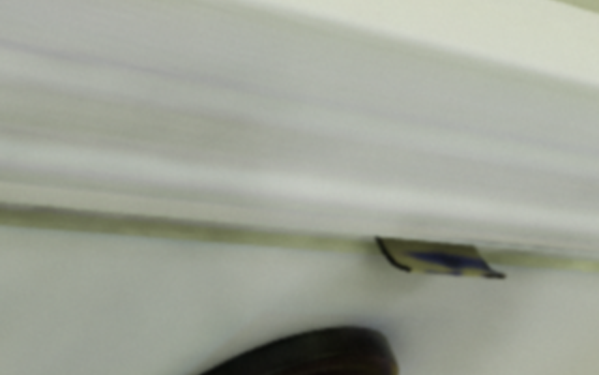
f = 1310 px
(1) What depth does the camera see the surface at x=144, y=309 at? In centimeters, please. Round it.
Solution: 26
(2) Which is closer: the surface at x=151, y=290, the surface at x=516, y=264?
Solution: surface at x=151, y=290
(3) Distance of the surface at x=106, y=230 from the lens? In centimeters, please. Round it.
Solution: 23
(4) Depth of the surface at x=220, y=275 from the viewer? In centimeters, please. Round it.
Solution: 26
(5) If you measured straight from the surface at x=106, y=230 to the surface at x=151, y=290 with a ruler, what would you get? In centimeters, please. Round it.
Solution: 3
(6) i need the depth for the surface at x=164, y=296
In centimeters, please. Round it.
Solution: 26
